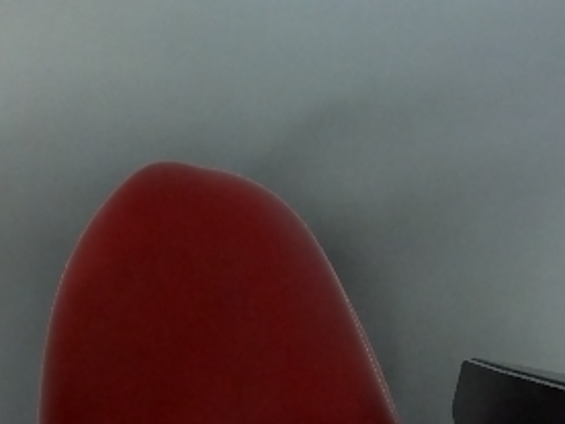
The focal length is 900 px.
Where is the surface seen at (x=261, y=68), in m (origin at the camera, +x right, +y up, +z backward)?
(-0.004, 0.027, -0.175)

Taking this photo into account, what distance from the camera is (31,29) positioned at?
0.183m

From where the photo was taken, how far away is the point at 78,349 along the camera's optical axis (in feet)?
0.415

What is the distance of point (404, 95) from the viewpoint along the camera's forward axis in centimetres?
17.0

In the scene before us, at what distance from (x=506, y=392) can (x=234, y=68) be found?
0.294 feet

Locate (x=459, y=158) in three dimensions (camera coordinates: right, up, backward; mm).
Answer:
(32, 10, -167)

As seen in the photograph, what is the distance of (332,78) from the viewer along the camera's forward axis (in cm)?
17.3

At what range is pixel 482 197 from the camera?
16.6 centimetres

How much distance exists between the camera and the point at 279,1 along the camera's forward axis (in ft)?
0.577

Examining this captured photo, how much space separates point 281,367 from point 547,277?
65 mm

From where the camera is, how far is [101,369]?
4.82 inches

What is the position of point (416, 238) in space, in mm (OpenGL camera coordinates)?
(25, -5, -167)

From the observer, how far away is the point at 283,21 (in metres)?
0.175

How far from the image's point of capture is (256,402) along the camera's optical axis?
11.7 centimetres
